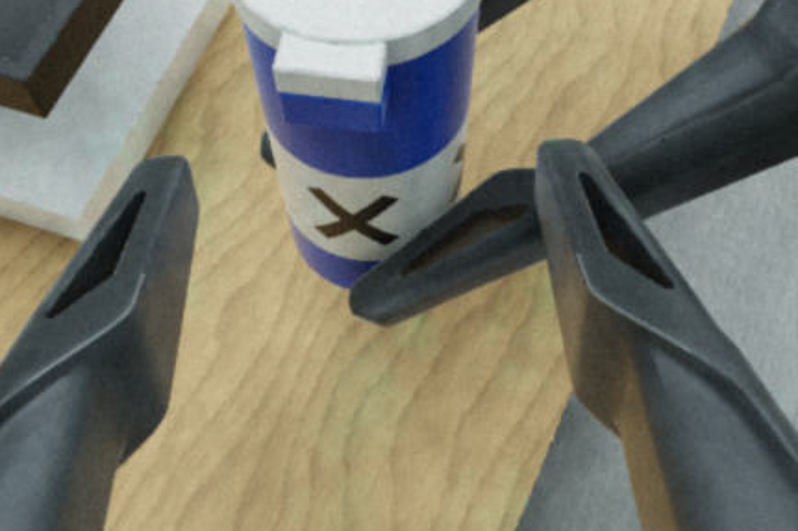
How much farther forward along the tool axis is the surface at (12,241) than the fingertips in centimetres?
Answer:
6.2 centimetres
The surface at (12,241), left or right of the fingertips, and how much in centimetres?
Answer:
7.6 centimetres left
